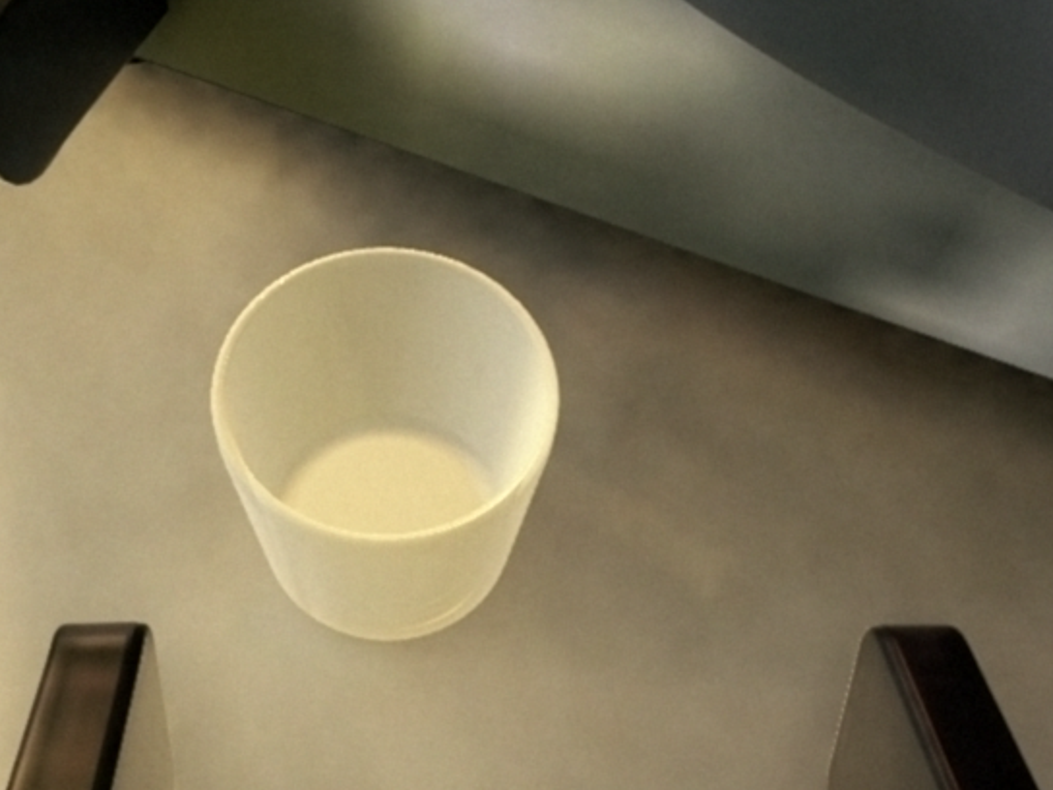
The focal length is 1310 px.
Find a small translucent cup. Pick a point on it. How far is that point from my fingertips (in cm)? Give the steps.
Where the fingertips would meet: pixel (496, 671), depth ≈ 11.1 cm
Small translucent cup: pixel (417, 514), depth ≈ 17.9 cm
Ahead = object depth - fingertip depth = 17.9 - 11.1 = 6.8 cm
Right of the fingertips ≈ -0.6 cm
Down from the fingertips ≈ -0.5 cm
Straight-line distance = sqrt(ahead^2 + right^2 + down^2) = sqrt(6.8^2 + (-0.6)^2 + (-0.5)^2) = 6.8 cm
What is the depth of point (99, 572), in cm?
17.8
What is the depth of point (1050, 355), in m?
0.164
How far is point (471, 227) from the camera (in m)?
0.209
